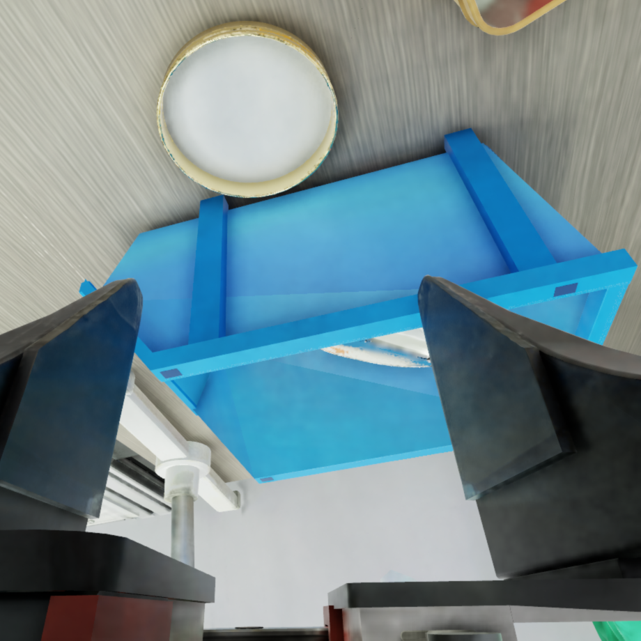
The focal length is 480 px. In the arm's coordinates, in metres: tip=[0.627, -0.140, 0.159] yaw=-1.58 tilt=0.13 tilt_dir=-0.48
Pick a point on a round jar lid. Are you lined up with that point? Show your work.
Round jar lid: pixel (251, 74)
Where the gripper would land: (262, 81)
Gap right in the image: about -0.004 m
Gap up in the image: about 0.003 m
Image right, in the arm's axes = (cos(yaw), sin(yaw)) = (cos(-1.58), sin(-1.58)) = (-0.009, -1.000)
Image up, in the arm's axes = (-sin(yaw), cos(yaw)) = (1.000, -0.009)
Move = gap right * image right + gap up * image up = -0.004 * (-0.009, -1.000) + 0.003 * (1.000, -0.009) = (0.003, 0.004) m
Target = tip + move = (0.627, -0.140) + (0.003, 0.004) = (0.630, -0.136) m
Distance to move = sqrt(0.003^2 + 0.004^2) = 0.005 m
Lined up (within 0.02 m)? 0.005 < 0.02, so yes
